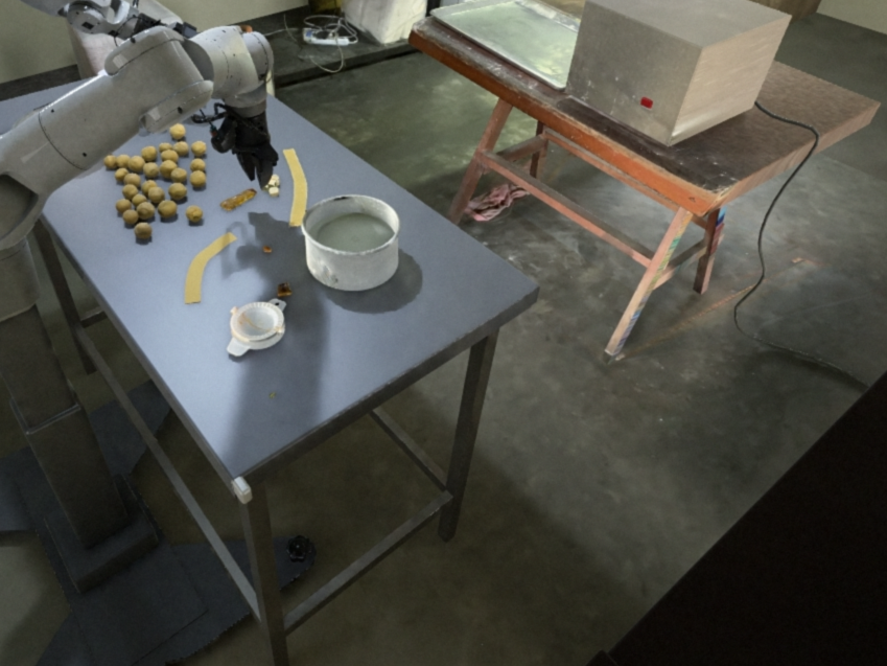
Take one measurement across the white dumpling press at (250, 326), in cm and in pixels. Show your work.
Actual size ≈ 9.0 cm
Edge pixels: (230, 326), (285, 328)
Apparent size = √((285 - 230)² + (328 - 326)²) = 55 px
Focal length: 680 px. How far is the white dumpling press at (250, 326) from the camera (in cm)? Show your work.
Distance from the camera = focal length × actual size / apparent size = 680 × 9.0 / 55 = 111.3 cm
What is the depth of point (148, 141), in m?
1.597
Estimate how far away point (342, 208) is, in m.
1.323
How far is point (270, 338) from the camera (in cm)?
111.7
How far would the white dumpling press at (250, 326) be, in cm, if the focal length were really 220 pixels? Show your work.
Distance from the camera = focal length × actual size / apparent size = 220 × 9.0 / 55 = 36.0 cm
